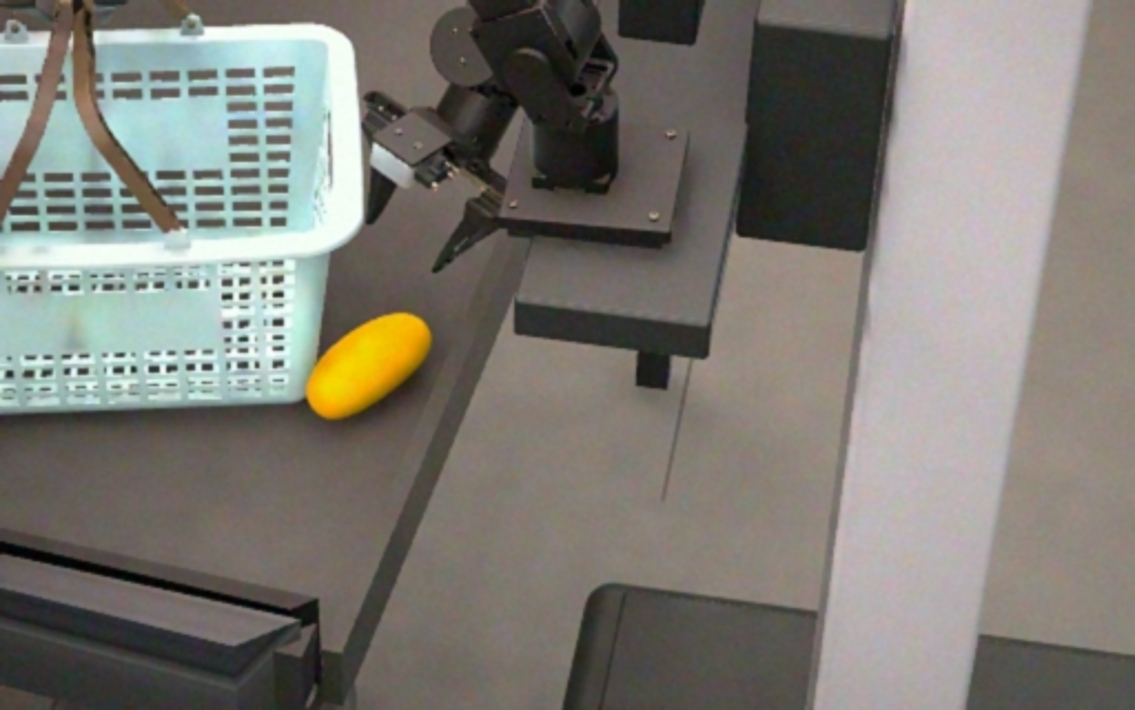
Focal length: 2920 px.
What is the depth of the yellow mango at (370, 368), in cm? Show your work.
Physical size ~ 5.5 cm
Opposite edges: (346, 336), (388, 392)
Apparent size = sqrt((388 - 346)**2 + (392 - 336)**2) = 70 px
Depth = focal length * physical size / apparent size = 2920 * 5.5 / 70 = 229.4 cm
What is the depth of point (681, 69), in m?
2.18
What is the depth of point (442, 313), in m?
2.42
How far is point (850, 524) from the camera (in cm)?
240.5
